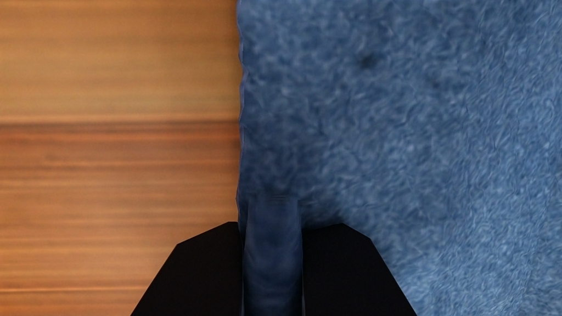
The spot at x=505, y=5 sits 0.071 metres from the camera.
The actual distance between the spot at x=415, y=144 and the spot at x=505, y=5 is close to 0.025 metres.
Of the spot at x=488, y=119 and the spot at x=524, y=265, nearest the camera position is the spot at x=488, y=119.
Looking through the camera, the spot at x=426, y=158 is about 0.079 metres away.
Relative to the camera, the spot at x=282, y=190 sits at a depth of 0.072 metres.
Looking through the camera, the spot at x=415, y=144 is about 0.077 metres away.
